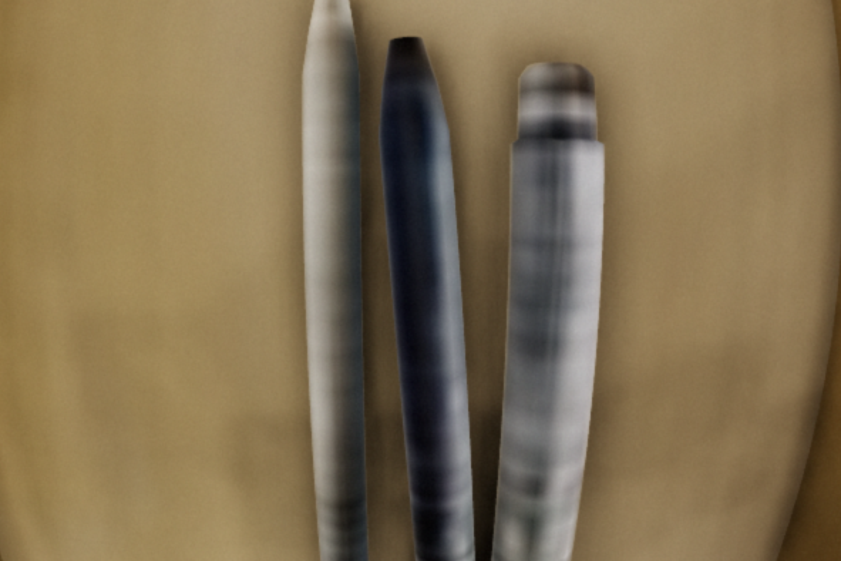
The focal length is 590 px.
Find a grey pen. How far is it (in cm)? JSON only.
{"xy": [333, 268], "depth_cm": 10.7}
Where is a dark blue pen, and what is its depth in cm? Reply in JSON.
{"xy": [436, 479], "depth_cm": 10.8}
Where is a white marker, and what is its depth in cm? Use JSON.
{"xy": [527, 517], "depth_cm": 10.5}
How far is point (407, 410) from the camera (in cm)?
11.0
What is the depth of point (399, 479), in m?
0.122
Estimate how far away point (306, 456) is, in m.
0.121
